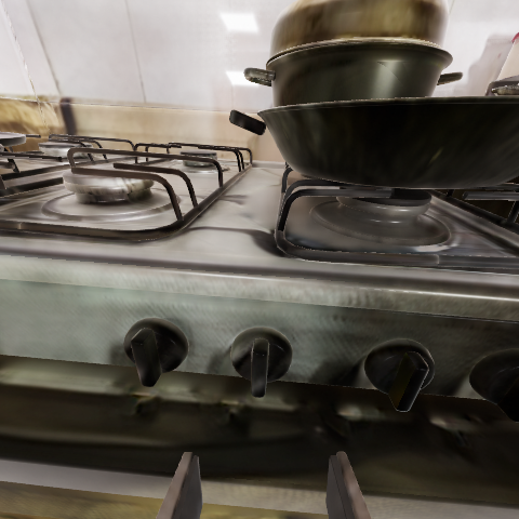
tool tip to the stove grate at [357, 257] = 12.0 cm
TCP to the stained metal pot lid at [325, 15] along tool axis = 23.9 cm
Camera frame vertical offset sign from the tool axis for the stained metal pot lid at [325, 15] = Up
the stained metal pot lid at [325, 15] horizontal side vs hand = Right
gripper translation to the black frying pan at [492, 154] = Right by 11.6 cm, then up by 14.4 cm, then forward by 5.3 cm
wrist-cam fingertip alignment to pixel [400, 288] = Right by 6.9 cm, then up by 7.8 cm
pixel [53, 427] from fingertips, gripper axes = Left by 15.1 cm, then down by 2.9 cm, then forward by 5.4 cm
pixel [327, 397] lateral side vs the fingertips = Right
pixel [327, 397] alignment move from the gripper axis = Right by 5.0 cm, then down by 2.9 cm
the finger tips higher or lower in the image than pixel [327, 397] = Lower
